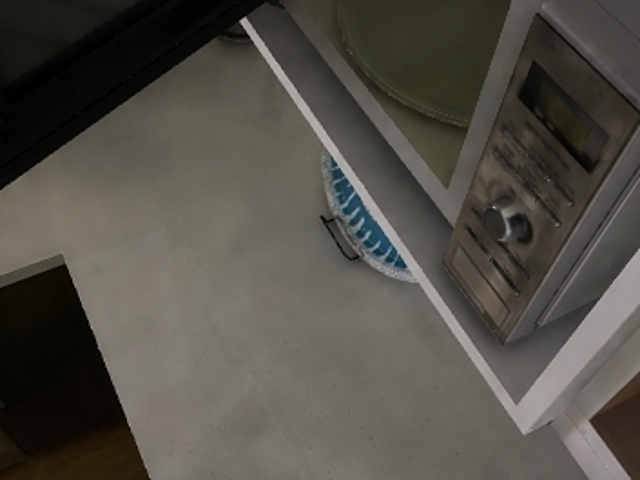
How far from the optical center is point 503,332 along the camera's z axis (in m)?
0.559

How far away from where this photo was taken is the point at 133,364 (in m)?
1.108

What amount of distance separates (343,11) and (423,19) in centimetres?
8.0

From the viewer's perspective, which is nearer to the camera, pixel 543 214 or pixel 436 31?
pixel 543 214

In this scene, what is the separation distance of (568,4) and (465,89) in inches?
10.89

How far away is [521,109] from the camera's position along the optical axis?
1.457 feet

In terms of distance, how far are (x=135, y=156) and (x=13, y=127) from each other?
0.734 metres

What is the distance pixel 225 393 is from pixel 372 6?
0.618 meters

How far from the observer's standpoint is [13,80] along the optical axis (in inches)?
23.93

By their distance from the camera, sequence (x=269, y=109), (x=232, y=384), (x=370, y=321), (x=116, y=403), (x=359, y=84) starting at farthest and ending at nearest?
(x=116, y=403) → (x=269, y=109) → (x=370, y=321) → (x=232, y=384) → (x=359, y=84)

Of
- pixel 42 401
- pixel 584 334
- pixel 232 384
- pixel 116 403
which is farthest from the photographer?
pixel 116 403

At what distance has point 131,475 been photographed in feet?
6.251

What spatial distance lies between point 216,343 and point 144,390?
0.131m

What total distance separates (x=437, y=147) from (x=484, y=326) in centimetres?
16.1

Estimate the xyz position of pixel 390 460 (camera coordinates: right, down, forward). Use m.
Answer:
(0.102, 0.319, 1.049)

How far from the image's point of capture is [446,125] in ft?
2.151

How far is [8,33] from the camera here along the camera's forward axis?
57.6 centimetres

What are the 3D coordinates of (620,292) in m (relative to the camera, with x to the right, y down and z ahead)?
(0.164, 0.029, 0.404)

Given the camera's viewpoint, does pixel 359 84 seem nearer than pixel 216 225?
Yes

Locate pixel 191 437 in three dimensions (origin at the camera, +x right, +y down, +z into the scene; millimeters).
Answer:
(-187, 287, 1050)

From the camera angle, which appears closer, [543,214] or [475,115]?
[543,214]

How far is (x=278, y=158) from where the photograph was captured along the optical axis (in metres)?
1.359

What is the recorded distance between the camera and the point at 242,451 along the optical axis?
1.043 metres
